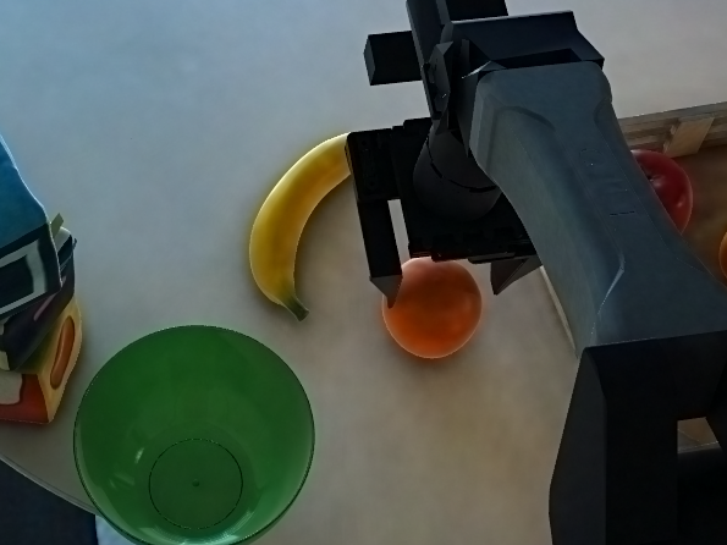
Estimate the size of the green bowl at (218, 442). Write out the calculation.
Physical size ~ 15.1 cm
Opposite edges: (110, 524), (278, 356)
Apparent size = sqrt((278 - 110)**2 + (524 - 356)**2) = 238 px
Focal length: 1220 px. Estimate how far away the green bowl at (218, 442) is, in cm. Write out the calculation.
Depth = focal length * physical size / apparent size = 1220 * 15.1 / 238 = 77.4 cm
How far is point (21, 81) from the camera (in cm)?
106.1
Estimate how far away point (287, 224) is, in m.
0.93
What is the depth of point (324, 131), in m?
1.03
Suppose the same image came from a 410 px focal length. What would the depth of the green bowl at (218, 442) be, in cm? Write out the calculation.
Depth = focal length * physical size / apparent size = 410 * 15.1 / 238 = 26.0 cm
